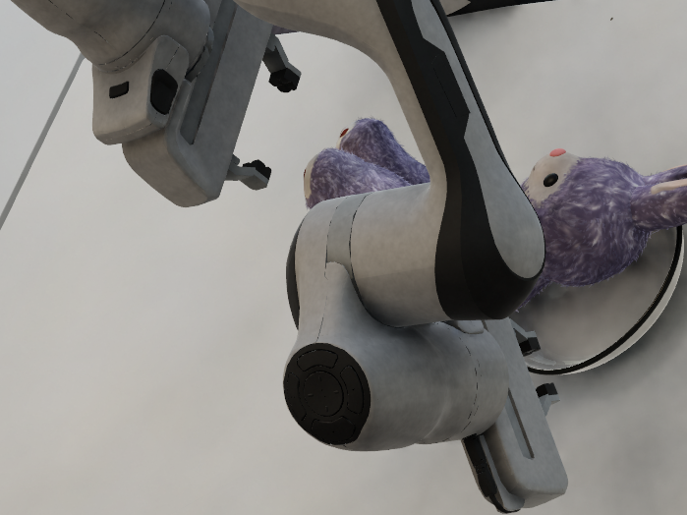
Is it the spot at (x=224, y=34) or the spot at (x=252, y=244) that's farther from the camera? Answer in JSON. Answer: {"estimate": "spot at (x=252, y=244)"}
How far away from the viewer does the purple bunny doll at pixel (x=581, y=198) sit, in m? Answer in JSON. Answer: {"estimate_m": 2.35}
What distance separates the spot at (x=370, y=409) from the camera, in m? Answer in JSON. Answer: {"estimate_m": 2.05}
